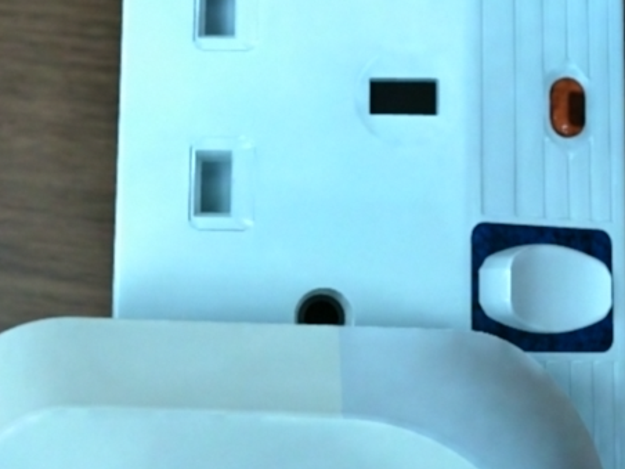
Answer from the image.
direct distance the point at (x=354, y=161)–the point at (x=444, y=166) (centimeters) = 1
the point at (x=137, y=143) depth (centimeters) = 11
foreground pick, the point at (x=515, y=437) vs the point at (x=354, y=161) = point at (x=515, y=437)
